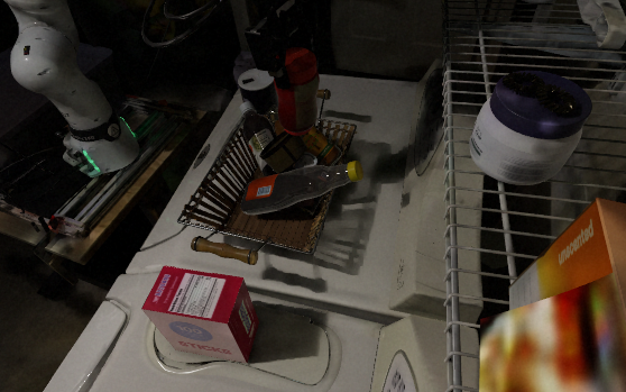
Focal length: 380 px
camera to the white jar @ 491,148 distance pls
Tell me briefly.
0.387 m from the camera.

camera to point 136,261 distance pls
Tell me briefly.
0.825 m from the camera.

camera to point 399,344 distance pls
Tell me briefly.
0.547 m from the camera.

camera to the brown wicker basket @ 278,228 distance pls
Tell me briefly.
0.761 m from the camera.

camera to the big clear bottle @ 281,198 distance pls
Tell me briefly.
0.700 m from the camera.

camera to point 293,273 distance pls
Tell me briefly.
0.705 m from the camera.

